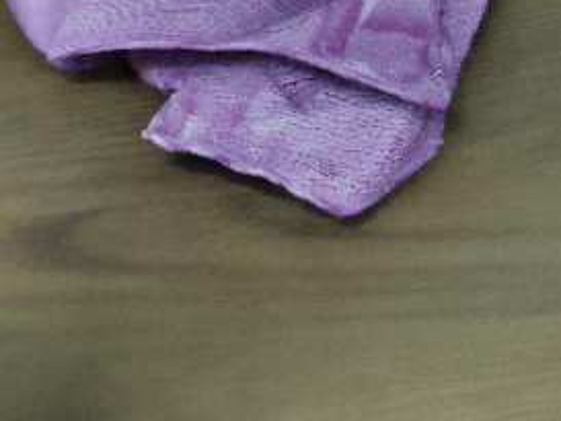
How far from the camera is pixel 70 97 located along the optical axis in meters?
2.05

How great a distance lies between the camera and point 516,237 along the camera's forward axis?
6.439ft

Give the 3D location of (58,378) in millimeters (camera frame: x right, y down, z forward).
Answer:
(-79, 60, 1904)

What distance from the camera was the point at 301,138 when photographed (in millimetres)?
1990

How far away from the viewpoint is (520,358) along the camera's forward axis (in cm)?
190.2

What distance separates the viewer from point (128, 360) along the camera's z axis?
1.91 meters

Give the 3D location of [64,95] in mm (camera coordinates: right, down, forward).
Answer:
(-83, -44, 2053)

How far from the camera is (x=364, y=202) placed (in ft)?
6.46

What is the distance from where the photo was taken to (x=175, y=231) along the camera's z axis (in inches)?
77.79

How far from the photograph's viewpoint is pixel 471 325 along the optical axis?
75.55 inches

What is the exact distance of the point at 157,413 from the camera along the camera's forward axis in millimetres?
1885
